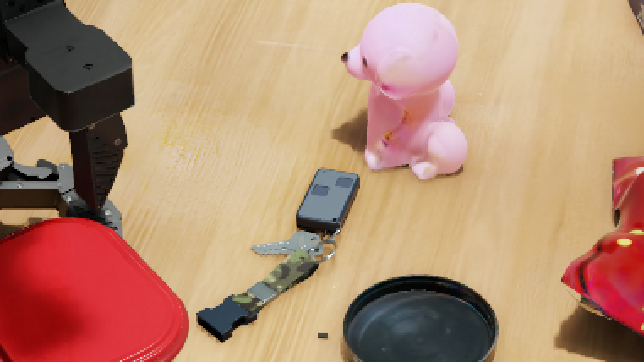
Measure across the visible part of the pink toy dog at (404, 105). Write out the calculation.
Physical size ~ 12.0 cm
Edge pixels: (396, 5), (409, 167)
Apparent size = sqrt((409 - 396)**2 + (167 - 5)**2) = 163 px
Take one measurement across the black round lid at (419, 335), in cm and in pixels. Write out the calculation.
Physical size ~ 10.1 cm
Edge pixels: (343, 335), (498, 335)
Apparent size = 498 - 343 = 155 px
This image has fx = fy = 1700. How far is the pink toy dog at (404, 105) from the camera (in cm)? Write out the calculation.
Distance from the camera = focal length * physical size / apparent size = 1700 * 12.0 / 163 = 125.2 cm
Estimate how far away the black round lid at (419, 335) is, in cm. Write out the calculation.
Distance from the camera = focal length * physical size / apparent size = 1700 * 10.1 / 155 = 110.8 cm
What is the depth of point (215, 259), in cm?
118.2
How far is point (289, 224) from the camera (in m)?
1.204
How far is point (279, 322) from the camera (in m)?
1.131
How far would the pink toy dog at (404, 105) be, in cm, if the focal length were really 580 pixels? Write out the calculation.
Distance from the camera = focal length * physical size / apparent size = 580 * 12.0 / 163 = 42.7 cm
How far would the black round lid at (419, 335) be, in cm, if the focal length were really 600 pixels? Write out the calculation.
Distance from the camera = focal length * physical size / apparent size = 600 * 10.1 / 155 = 39.1 cm
